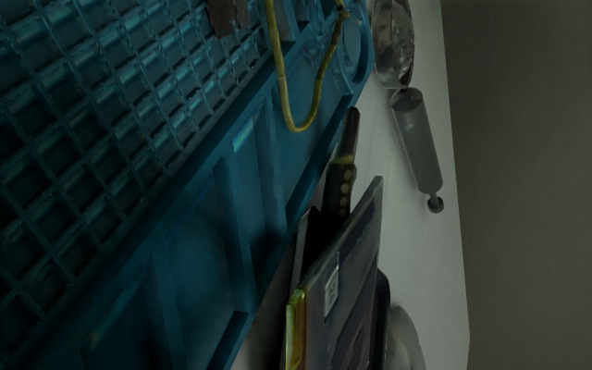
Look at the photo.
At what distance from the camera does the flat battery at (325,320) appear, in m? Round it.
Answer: approx. 0.15m
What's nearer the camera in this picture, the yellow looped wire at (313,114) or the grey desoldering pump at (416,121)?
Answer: the yellow looped wire
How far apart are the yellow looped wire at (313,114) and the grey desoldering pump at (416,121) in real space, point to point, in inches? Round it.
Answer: approx. 5in
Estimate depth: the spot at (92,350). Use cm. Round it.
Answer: approx. 9cm
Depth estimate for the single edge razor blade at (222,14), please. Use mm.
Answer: approx. 126mm
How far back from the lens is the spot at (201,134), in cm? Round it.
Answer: approx. 12cm
